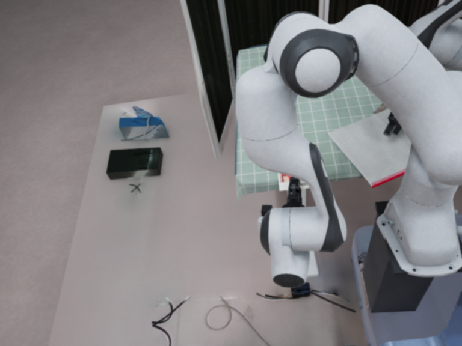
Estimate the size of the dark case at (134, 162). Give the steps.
Actual size ≈ 30.5 cm
Opposite edges: (107, 164), (162, 161)
Size in the image = √((162 - 107)² + (164 - 161)²) = 55 px
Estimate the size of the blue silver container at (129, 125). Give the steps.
Actual size ≈ 27.9 cm
Opposite edges: (119, 129), (165, 127)
Size in the image = √((165 - 119)² + (129 - 127)²) = 46 px
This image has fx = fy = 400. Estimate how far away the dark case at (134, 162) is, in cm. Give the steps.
Depth = focal length · actual size / size in the image = 400 · 30.5 / 55 = 221.8 cm
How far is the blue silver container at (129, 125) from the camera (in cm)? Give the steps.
Depth = focal length · actual size / size in the image = 400 · 27.9 / 46 = 242.6 cm
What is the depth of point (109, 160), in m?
2.284
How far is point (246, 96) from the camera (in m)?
0.685
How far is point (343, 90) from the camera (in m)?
1.378
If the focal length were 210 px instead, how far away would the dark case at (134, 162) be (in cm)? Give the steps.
Depth = focal length · actual size / size in the image = 210 · 30.5 / 55 = 116.5 cm
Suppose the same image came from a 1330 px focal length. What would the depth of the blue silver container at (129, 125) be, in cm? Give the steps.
Depth = focal length · actual size / size in the image = 1330 · 27.9 / 46 = 806.7 cm
